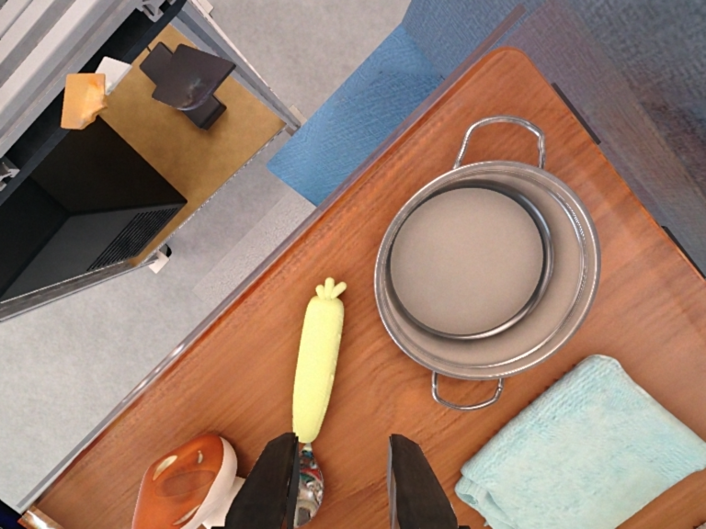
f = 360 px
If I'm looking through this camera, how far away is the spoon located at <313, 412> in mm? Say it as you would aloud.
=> One hundred ninety-five millimetres.
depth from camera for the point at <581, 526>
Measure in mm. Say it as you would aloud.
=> Two hundred fifteen millimetres.
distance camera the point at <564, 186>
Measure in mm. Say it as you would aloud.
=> One hundred fifty millimetres.
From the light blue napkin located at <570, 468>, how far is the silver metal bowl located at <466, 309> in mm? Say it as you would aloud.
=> One hundred thirteen millimetres.
